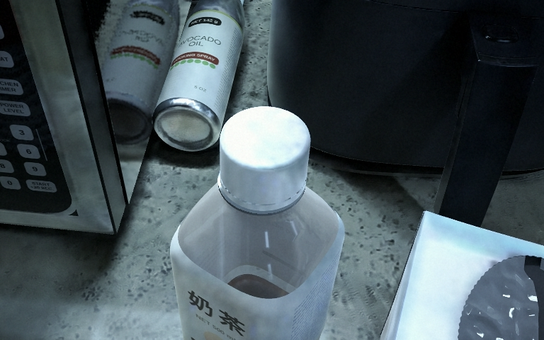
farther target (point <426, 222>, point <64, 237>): point <64, 237>
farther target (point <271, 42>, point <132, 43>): point <271, 42>
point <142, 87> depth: 433 millimeters
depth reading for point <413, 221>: 458 millimeters
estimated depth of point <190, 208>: 458 millimeters
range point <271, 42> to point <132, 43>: 125 millimeters
